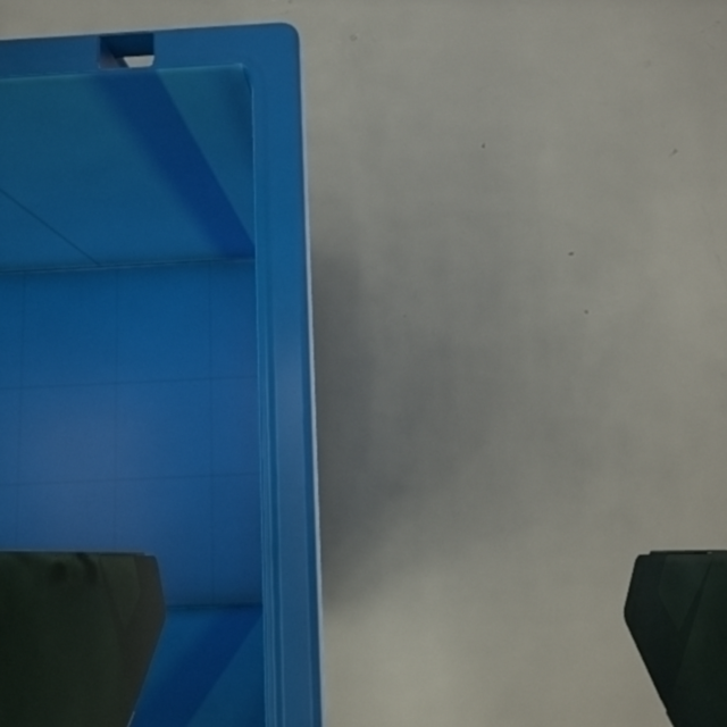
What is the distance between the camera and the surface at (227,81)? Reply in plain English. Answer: Along the camera's viewing axis, the surface at (227,81) is 134mm out.
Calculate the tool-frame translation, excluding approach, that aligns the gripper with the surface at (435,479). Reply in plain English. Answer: The in-plane displacement from the gripper axis to the surface at (435,479) amounts to 23mm to the right and 86mm down.
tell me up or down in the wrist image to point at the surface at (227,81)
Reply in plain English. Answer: To aim directly at the surface at (227,81), the end effector must shift, in its own camera frame, up.
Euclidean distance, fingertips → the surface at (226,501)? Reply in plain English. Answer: The straight-line distance between the gripper tips and the surface at (226,501) is 149mm.
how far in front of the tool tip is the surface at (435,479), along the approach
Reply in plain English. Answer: The remaining forward travel before the fingers are even with the surface at (435,479) is 132mm.
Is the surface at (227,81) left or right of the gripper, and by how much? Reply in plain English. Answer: In the left-right direction, the surface at (227,81) is displaced from the claw by 32mm to the left.
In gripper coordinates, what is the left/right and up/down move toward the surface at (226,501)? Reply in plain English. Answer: The alignment correction needed for the surface at (226,501) in the gripper's own frame is 51mm to the left and 82mm down.
